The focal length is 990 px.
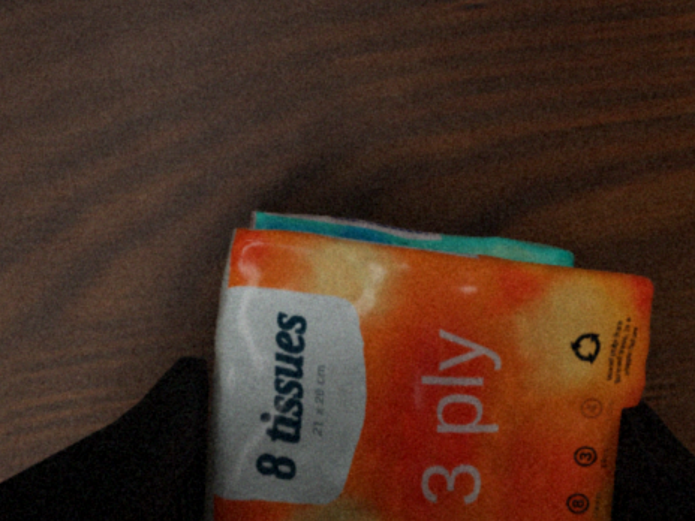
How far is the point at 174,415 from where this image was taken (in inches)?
5.44

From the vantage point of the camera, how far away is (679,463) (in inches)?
5.66

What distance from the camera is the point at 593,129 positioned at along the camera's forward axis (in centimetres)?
23.7

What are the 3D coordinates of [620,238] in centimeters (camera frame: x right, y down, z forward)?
(6.6, -0.5, 23.9)

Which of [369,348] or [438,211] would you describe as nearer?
[369,348]

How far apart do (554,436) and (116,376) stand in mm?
103

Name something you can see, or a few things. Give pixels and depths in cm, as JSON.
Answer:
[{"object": "orange tissue pack", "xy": [339, 425], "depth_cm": 15.9}]

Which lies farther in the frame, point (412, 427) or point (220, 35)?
point (220, 35)

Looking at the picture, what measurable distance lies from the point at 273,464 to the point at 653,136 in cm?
13.5

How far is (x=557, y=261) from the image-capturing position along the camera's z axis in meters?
0.210

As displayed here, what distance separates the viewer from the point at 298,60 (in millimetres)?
225

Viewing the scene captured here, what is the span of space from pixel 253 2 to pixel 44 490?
0.141 metres

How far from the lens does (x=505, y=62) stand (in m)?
0.233

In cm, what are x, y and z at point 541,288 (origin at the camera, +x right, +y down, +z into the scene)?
(3.2, 0.5, 16.2)

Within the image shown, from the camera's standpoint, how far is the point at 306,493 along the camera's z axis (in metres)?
0.158

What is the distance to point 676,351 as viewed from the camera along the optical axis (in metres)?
0.243

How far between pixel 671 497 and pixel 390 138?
0.116 meters

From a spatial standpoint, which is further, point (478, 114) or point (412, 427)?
point (478, 114)
